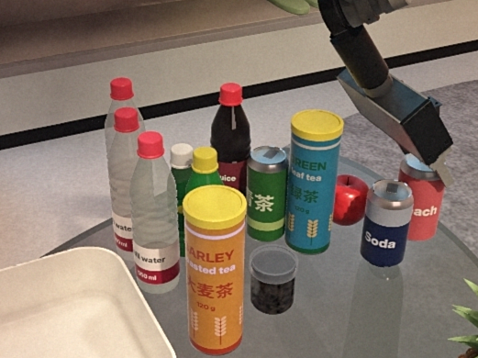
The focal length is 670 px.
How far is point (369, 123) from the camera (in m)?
2.084
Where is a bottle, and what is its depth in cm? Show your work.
Position in the image: (157, 174)
Opposite edges: (132, 226), (177, 224)
Apparent size = √((177 - 132)² + (226 - 224)²) = 45 px
Actual size ≈ 5.7 cm
Distance from the camera = focal length · actual size / apparent size = 670 · 5.7 / 45 = 84.9 cm
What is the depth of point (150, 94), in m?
2.071
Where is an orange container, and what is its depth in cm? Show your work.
Position in the image: (208, 299)
Opposite edges: (187, 286), (242, 286)
Apparent size = 242 - 187 = 55 px
Actual size ≈ 6.3 cm
Distance from the camera = focal length · actual size / apparent size = 670 · 6.3 / 55 = 76.7 cm
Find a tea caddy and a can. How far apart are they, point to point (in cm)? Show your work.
Tea caddy: at (318, 192), depth ≈ 89.3 cm
Can: at (383, 252), depth ≈ 90.5 cm
Difference across the image ≈ 12.0 cm
Depth difference = 90.5 - 89.3 = 1.2 cm
Total distance = √(difference across the image² + depth difference²) = √(12.0² + 1.2²) = 12.1 cm
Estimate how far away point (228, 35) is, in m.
2.084
